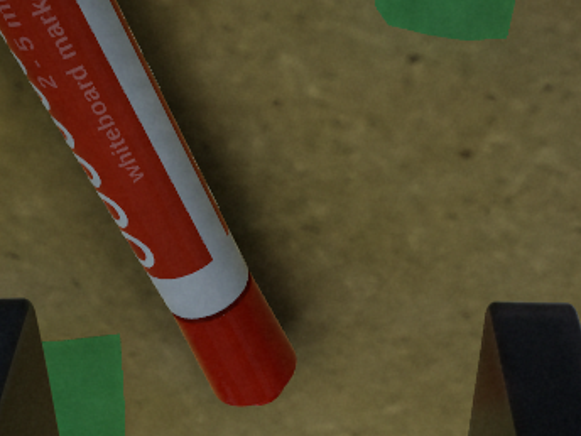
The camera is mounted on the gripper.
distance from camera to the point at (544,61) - 17.3 cm
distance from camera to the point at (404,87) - 17.8 cm
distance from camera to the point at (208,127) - 18.6 cm
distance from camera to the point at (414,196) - 19.3 cm
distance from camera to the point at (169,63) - 17.8 cm
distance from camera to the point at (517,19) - 16.9 cm
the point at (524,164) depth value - 18.7 cm
